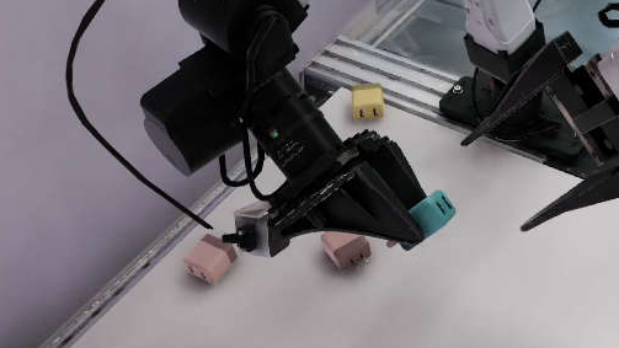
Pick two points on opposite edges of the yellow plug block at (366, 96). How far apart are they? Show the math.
Actual span ≈ 5.0 cm
Opposite edges: (365, 83), (369, 119)
Span in the image = sqrt((369 - 365)^2 + (119 - 83)^2) = 36 px
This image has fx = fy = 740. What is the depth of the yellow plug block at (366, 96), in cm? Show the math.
Depth = focal length * actual span / span in the image = 740 * 5.0 / 36 = 102.8 cm
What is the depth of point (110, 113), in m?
0.813
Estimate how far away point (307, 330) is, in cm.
79.0
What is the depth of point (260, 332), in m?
0.793
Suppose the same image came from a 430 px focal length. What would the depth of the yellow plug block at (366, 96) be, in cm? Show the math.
Depth = focal length * actual span / span in the image = 430 * 5.0 / 36 = 59.7 cm
